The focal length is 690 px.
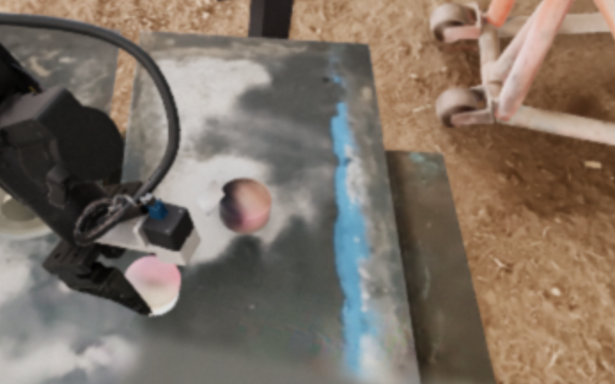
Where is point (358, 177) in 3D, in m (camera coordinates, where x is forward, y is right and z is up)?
(0.848, 0.063, 0.017)

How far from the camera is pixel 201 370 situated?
68.4 cm

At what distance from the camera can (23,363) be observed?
667 mm

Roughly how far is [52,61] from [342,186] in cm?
40.7

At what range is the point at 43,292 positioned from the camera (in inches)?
27.98

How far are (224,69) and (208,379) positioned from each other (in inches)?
16.73

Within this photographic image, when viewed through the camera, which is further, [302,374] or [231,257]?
[231,257]

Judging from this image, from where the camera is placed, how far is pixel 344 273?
30.25 inches

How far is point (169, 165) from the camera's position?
56.6 centimetres

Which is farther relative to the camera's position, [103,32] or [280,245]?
[280,245]

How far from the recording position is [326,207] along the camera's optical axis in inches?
32.15

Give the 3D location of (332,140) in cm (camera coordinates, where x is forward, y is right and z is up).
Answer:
(87.7, 3.1, 6.5)

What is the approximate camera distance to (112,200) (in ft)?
1.912

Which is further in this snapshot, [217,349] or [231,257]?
[231,257]

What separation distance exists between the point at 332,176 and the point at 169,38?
305mm

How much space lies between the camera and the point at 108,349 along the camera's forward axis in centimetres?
68.5

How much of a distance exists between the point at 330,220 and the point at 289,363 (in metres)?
0.183
